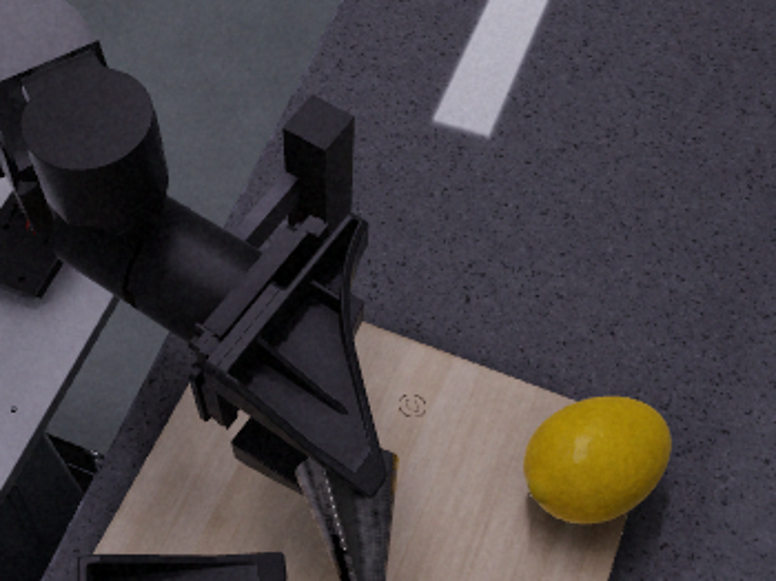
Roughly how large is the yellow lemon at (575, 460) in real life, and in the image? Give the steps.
True span ≈ 8.0 cm
Edge pixels: (523, 460), (669, 460)
Span in pixels = 669 - 523 = 146 px
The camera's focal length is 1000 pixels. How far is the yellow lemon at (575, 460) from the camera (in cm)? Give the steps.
Depth = focal length * true span / span in pixels = 1000 * 8.0 / 146 = 54.8 cm
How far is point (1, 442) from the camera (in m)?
0.764
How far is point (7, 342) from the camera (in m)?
0.811
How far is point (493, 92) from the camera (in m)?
0.784
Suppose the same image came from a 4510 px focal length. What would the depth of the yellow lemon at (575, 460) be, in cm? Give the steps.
Depth = focal length * true span / span in pixels = 4510 * 8.0 / 146 = 247.1 cm
